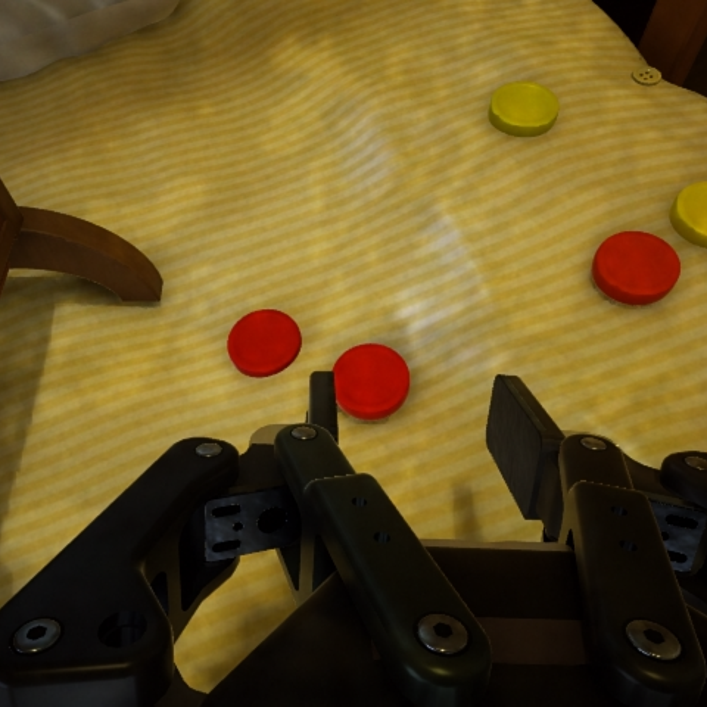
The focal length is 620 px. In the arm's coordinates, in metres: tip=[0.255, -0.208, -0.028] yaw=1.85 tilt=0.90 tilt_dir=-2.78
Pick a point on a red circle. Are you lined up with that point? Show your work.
Red circle: at (380, 370)
Going straight down, the gripper lands at: (397, 484)
Gap right in the picture ≈ -0.005 m
Gap up in the picture ≈ 0.044 m
Picture right, in the arm's axes = (cos(yaw), sin(yaw)) = (cos(1.85), sin(1.85)) = (-0.276, 0.961)
Picture up, in the arm's axes = (-sin(yaw), cos(yaw)) = (-0.961, -0.276)
Move = gap right × picture right + gap up × picture up = -0.005 × (-0.276, 0.961) + 0.044 × (-0.961, -0.276) = (-0.041, -0.017) m
Target = tip + move = (0.255, -0.208) + (-0.041, -0.017) = (0.214, -0.225) m
Length of the move = √((-0.041)² + (-0.017)²) = 0.044 m
Lined up (within 0.02 m)? 0.044 ≥ 0.02, so no
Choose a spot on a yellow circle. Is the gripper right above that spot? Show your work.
Yellow circle: at (701, 203)
Going straight down, the gripper lands at: (397, 484)
Gap right in the picture ≈ 0.131 m
Gap up in the picture ≈ 0.111 m
Picture right, in the arm's axes = (cos(yaw), sin(yaw)) = (cos(1.85), sin(1.85)) = (-0.276, 0.961)
Picture up, in the arm's axes = (-sin(yaw), cos(yaw)) = (-0.961, -0.276)
Move = gap right × picture right + gap up × picture up = 0.131 × (-0.276, 0.961) + 0.111 × (-0.961, -0.276) = (-0.143, 0.095) m
Target = tip + move = (0.255, -0.208) + (-0.143, 0.095) = (0.112, -0.113) m
Length of the move = √((-0.143)² + 0.095²) = 0.172 m
Lined up (within 0.02 m)? 0.172 ≥ 0.02, so no
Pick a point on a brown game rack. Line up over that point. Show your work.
Brown game rack: at (12, 237)
Going straight down, the gripper lands at: (397, 484)
Gap right in the picture ≈ -0.146 m
Gap up in the picture ≈ 0.080 m
Picture right, in the arm's axes = (cos(yaw), sin(yaw)) = (cos(1.85), sin(1.85)) = (-0.276, 0.961)
Picture up, in the arm's axes = (-sin(yaw), cos(yaw)) = (-0.961, -0.276)
Move = gap right × picture right + gap up × picture up = -0.146 × (-0.276, 0.961) + 0.080 × (-0.961, -0.276) = (-0.037, -0.162) m
Target = tip + move = (0.255, -0.208) + (-0.037, -0.162) = (0.218, -0.370) m
Length of the move = √((-0.037)² + (-0.162)²) = 0.166 m
Lined up already (within 0.02 m)? 0.166 ≥ 0.02, so no
